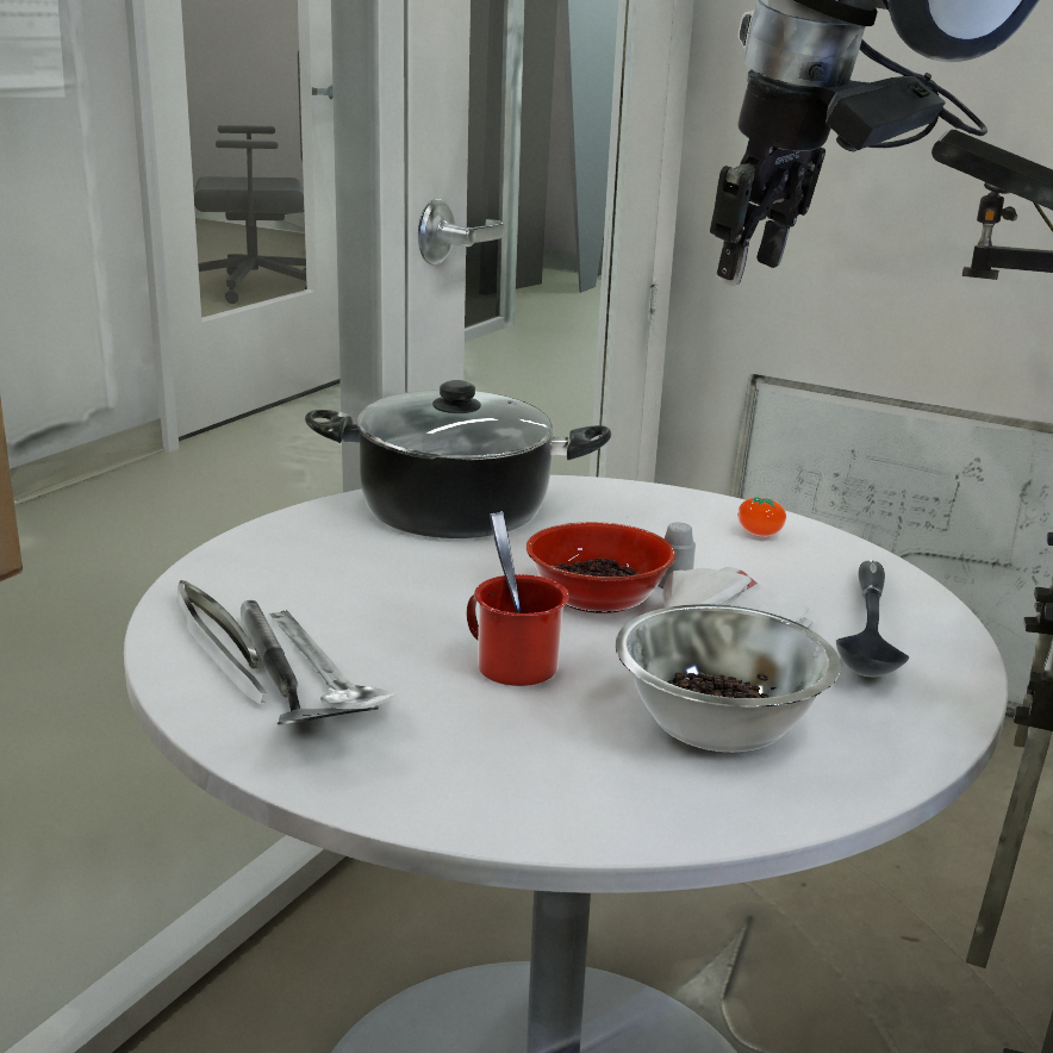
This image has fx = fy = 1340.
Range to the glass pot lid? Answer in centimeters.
165

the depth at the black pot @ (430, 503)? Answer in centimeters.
160

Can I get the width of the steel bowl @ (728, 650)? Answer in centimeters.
18

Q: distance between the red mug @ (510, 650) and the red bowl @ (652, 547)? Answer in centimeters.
30

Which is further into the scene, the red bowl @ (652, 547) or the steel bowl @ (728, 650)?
red bowl

